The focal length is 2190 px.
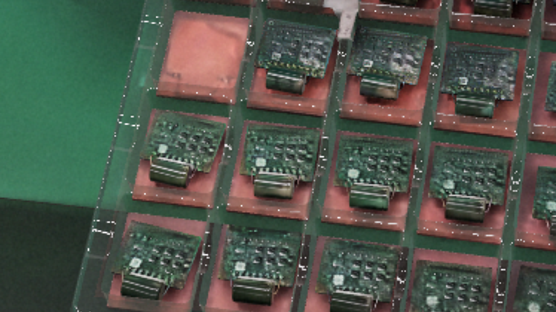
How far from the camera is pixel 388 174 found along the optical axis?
151.5 cm

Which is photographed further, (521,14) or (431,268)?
(521,14)

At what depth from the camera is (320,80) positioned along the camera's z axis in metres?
1.566

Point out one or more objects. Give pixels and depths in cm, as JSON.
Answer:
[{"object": "green circuit board", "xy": [298, 49], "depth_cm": 157.2}]

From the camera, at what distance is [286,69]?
1554 millimetres

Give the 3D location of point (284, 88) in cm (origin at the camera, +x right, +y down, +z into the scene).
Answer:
(0.5, -4.8, 155.0)

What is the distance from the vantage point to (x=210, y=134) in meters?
1.539

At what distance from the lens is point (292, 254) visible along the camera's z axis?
148.7 cm

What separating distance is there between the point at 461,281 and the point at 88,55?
12.92 inches

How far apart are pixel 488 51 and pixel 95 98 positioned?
28.3 cm

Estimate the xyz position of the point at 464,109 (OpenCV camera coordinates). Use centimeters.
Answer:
(13.0, -3.3, 153.2)

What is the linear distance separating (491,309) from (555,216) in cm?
8.0

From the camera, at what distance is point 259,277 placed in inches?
58.20

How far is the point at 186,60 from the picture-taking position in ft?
5.187

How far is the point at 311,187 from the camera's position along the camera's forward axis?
4.989 feet

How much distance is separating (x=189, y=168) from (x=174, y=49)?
0.112 meters

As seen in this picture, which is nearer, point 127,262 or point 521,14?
point 127,262
